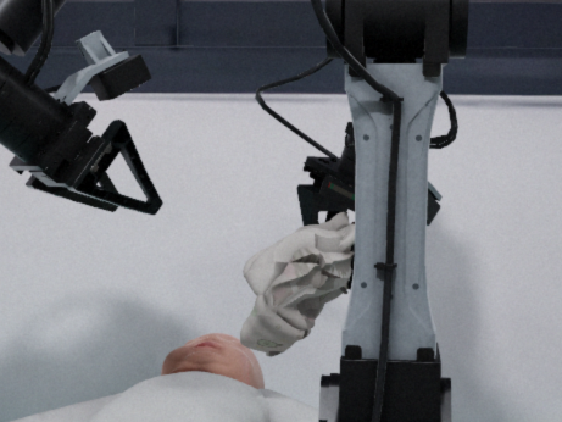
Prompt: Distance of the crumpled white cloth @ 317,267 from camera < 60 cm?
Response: no

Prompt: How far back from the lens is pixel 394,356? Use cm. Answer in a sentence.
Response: From where the picture was taken, pixel 394,356 is about 73.8 cm away.

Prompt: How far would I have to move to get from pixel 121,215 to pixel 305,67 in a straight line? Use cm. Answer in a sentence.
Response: The distance from pixel 121,215 to pixel 305,67 is 27.6 cm.

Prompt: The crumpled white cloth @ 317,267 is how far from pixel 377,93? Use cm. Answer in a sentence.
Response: The crumpled white cloth @ 317,267 lies at a distance from pixel 377,93 of about 27.0 cm.

